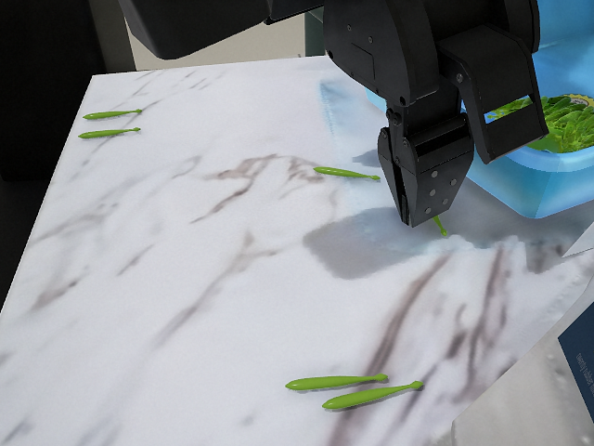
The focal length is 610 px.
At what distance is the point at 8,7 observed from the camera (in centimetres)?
62.5

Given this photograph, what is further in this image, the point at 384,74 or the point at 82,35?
the point at 82,35

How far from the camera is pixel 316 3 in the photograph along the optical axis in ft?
1.072

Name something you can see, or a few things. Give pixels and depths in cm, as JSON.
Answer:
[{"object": "green soft lure", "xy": [326, 171], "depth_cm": 40.5}]

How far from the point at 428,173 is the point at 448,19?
0.083m

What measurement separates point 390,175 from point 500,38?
104 millimetres

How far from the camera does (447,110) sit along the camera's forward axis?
0.314m

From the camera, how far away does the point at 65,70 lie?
0.667m

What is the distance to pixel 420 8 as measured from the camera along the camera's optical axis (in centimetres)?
24.8

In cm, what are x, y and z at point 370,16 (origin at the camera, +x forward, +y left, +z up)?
(25.7, -3.1, 8.7)

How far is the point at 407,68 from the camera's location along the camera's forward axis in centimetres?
24.8

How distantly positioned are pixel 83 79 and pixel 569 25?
1.640 feet

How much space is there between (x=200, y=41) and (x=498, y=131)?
0.128 meters

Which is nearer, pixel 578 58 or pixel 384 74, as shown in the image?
pixel 384 74

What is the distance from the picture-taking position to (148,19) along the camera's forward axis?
0.206m

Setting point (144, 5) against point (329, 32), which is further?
point (329, 32)

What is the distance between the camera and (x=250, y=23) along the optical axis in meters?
0.219

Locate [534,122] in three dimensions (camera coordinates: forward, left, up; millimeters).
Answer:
(261, -103, 44)
